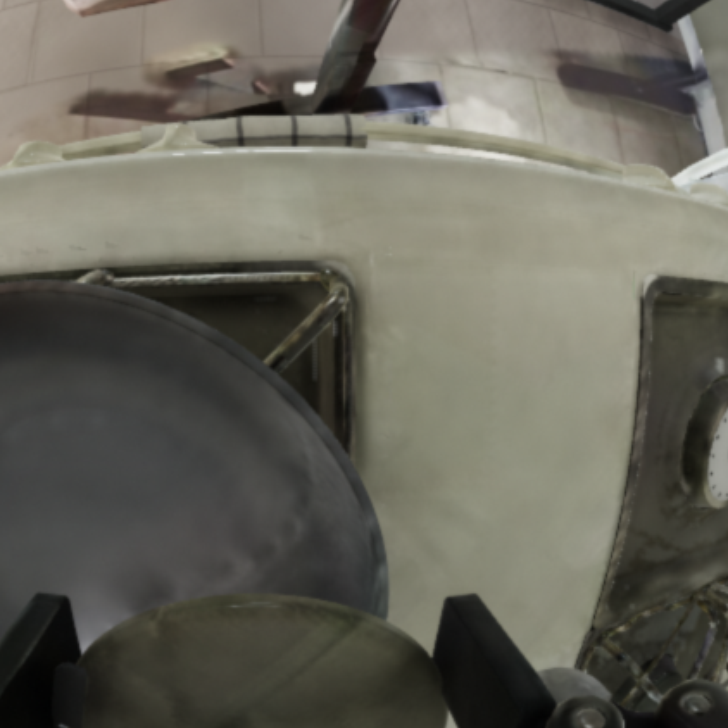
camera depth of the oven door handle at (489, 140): 34.8 centimeters
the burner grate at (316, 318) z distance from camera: 16.9 centimeters
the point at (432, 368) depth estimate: 21.9 centimeters
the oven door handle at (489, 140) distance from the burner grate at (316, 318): 26.8 centimeters
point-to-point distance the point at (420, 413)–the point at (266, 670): 15.3 centimeters
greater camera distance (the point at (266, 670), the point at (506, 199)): the point at (506, 199)
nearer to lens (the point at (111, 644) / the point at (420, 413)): the point at (111, 644)
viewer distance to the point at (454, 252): 21.3 centimeters
